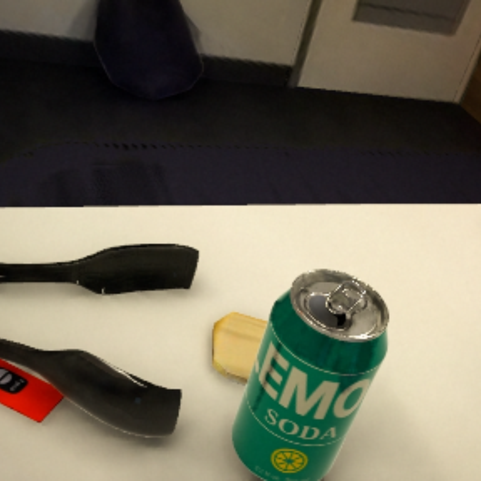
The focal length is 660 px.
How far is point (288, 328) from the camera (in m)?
0.33
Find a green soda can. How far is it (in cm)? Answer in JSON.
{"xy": [304, 394], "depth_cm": 33.9}
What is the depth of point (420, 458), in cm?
43.4
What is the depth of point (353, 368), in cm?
33.0
